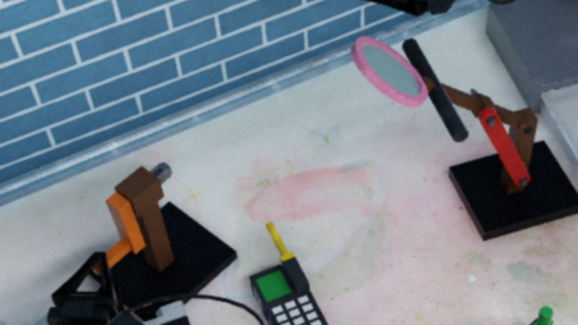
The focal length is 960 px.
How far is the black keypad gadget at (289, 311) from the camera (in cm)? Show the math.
Physical size ≈ 6.3 cm
Edges: (267, 322), (315, 299)
Size in the image = √((315 - 267)² + (322 - 299)²) = 53 px
Depth = focal length · physical size / size in the image = 960 · 6.3 / 53 = 114.1 cm
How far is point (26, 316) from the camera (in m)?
1.136
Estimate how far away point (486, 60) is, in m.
1.340
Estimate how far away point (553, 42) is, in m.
1.278
